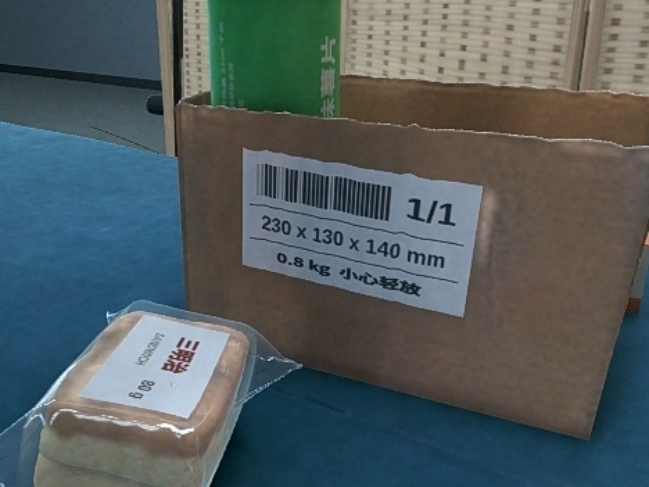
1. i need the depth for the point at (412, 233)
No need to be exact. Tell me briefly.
34 centimetres, roughly.
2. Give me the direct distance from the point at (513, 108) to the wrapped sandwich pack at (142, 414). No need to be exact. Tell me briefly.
Just about 30 centimetres.
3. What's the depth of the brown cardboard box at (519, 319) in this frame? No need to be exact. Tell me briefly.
Somewhere near 34 centimetres.
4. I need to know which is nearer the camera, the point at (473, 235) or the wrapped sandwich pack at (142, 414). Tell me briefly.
I'd say the wrapped sandwich pack at (142, 414).
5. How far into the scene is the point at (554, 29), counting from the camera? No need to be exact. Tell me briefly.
Roughly 112 centimetres from the viewpoint.
